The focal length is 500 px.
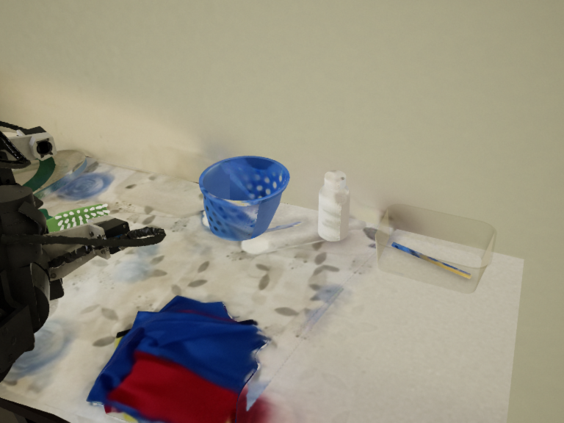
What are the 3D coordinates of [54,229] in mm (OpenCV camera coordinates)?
(-280, 22, 617)

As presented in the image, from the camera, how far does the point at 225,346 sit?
588 millimetres

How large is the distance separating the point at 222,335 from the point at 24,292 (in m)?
0.242

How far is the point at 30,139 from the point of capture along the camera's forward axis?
27.87 inches

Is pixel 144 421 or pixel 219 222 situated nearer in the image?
pixel 144 421

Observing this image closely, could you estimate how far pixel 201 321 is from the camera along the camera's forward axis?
0.617m

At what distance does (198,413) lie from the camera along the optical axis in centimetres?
51.9

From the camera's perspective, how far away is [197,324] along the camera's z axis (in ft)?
1.998

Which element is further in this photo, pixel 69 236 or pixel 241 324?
pixel 241 324

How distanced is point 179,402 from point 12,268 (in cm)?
22.3

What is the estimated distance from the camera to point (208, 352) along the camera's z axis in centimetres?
57.7

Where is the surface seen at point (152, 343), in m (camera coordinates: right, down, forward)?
(-0.150, 0.152, 0.579)

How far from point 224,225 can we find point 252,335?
19.8 centimetres

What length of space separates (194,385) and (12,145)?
38.3 cm

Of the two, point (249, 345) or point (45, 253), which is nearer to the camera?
point (45, 253)

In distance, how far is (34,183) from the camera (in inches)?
33.87

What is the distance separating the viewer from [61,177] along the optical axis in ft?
2.989
